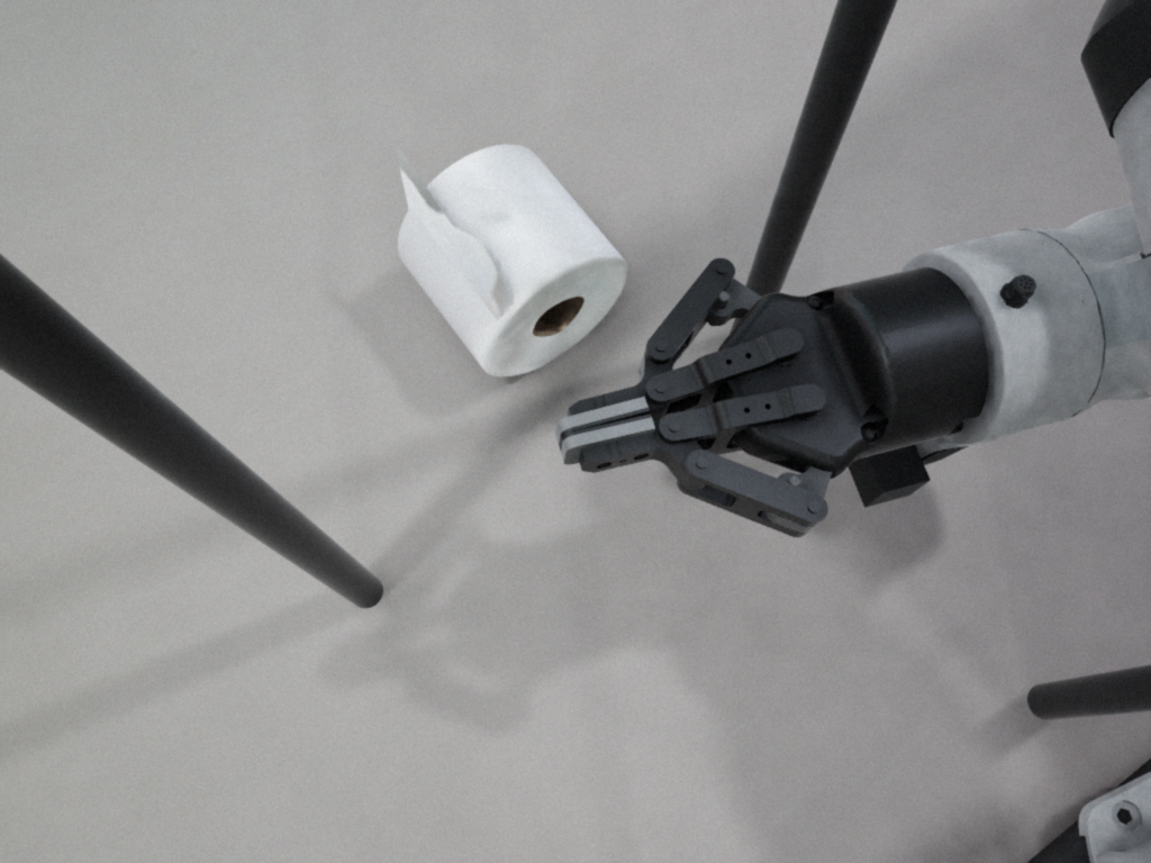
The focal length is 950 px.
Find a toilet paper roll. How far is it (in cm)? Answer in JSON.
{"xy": [499, 290], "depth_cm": 55.7}
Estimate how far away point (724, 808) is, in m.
0.573
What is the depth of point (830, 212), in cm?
70.6
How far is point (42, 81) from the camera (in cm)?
75.6
